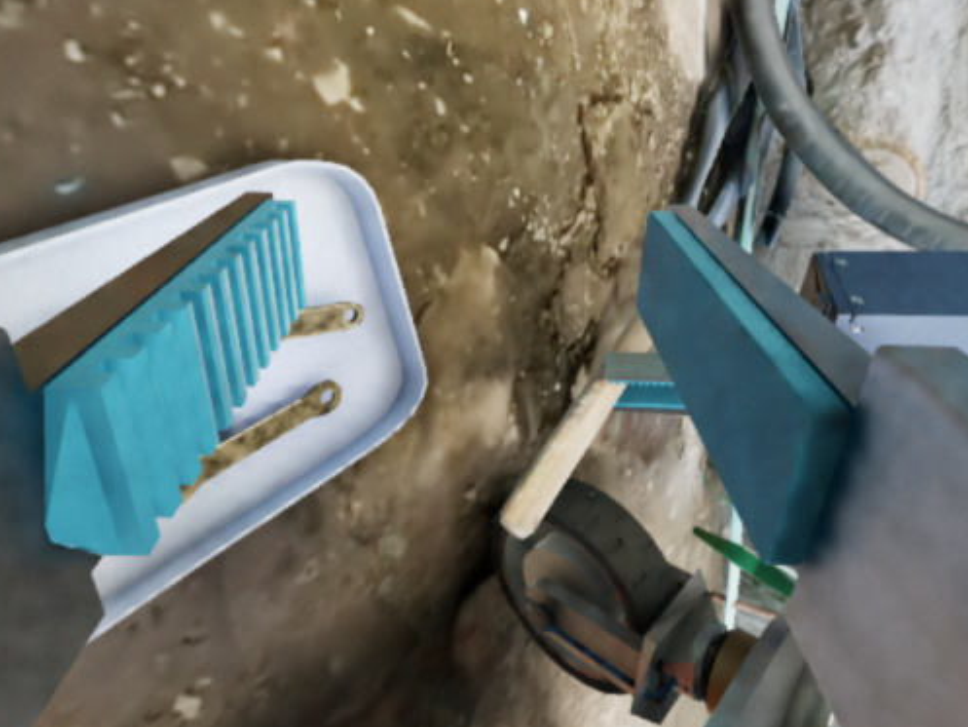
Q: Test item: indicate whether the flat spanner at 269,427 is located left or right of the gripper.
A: left
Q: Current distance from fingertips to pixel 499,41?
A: 40.2 cm
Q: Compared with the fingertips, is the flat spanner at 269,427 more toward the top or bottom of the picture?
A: bottom
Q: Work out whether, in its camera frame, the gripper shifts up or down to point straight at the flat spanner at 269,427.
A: down
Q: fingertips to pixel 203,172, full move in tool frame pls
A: 14.7 cm to the left, 4.3 cm down, 23.2 cm forward
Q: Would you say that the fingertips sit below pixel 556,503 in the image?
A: no
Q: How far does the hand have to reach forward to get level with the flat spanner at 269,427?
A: 19.4 cm
